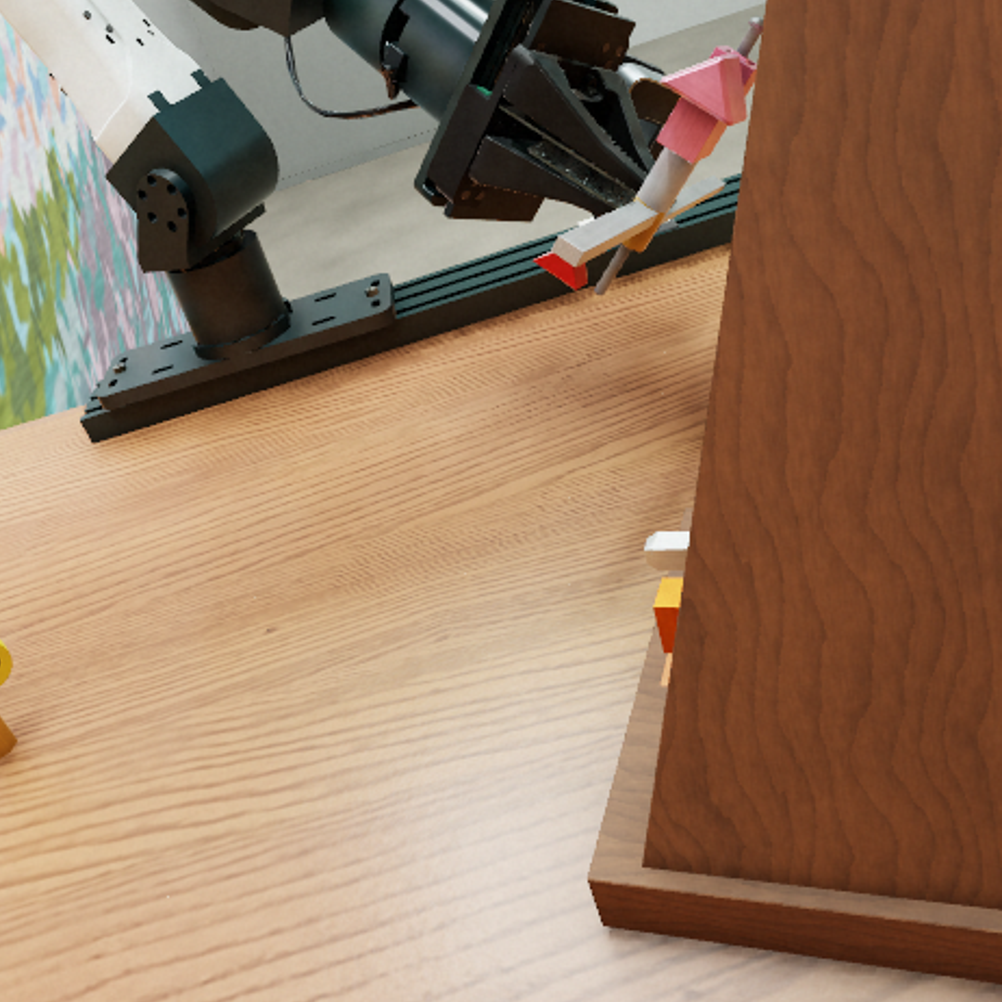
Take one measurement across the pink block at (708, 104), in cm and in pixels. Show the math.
True span ~ 2.5 cm
Opposite edges: (677, 71), (728, 125)
Apparent span = sqrt((728 - 677)**2 + (125 - 71)**2) = 74 px
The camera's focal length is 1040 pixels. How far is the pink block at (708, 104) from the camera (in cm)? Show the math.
Depth = focal length * true span / apparent span = 1040 * 2.5 / 74 = 35.1 cm
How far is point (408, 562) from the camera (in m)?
0.47
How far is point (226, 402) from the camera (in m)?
0.68
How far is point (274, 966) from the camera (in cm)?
31.9
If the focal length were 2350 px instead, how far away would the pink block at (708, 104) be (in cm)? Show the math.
Depth = focal length * true span / apparent span = 2350 * 2.5 / 74 = 79.4 cm
